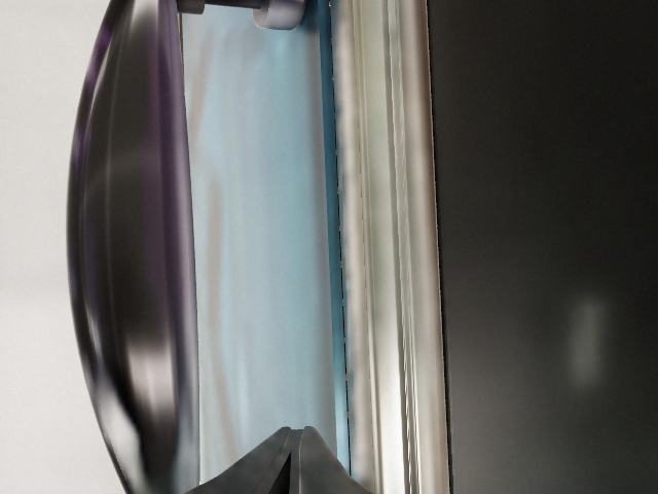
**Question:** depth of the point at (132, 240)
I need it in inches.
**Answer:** ~5.4 in

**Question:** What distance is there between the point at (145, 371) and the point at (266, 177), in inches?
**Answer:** ~2.7 in

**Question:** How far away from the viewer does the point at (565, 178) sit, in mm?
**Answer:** ~162 mm

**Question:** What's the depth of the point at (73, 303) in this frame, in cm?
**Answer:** ~13.7 cm

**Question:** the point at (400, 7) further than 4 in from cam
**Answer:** yes

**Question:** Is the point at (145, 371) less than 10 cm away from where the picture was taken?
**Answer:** no

